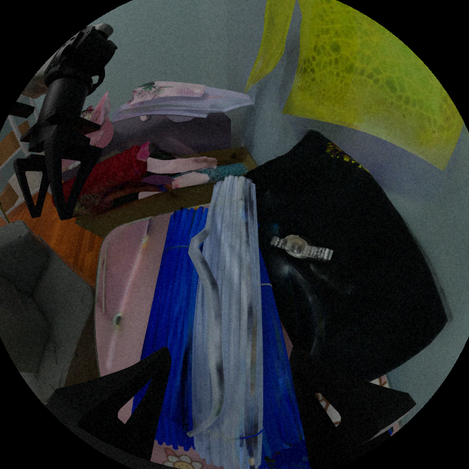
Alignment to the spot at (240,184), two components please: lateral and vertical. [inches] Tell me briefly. About 0.4 inches right and 4.5 inches up.
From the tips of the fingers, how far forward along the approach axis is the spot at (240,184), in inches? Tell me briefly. Something like 5.0 inches.
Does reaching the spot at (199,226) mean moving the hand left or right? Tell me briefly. left
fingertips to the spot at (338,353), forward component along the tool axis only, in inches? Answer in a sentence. The spot at (338,353) is 1.2 inches ahead.
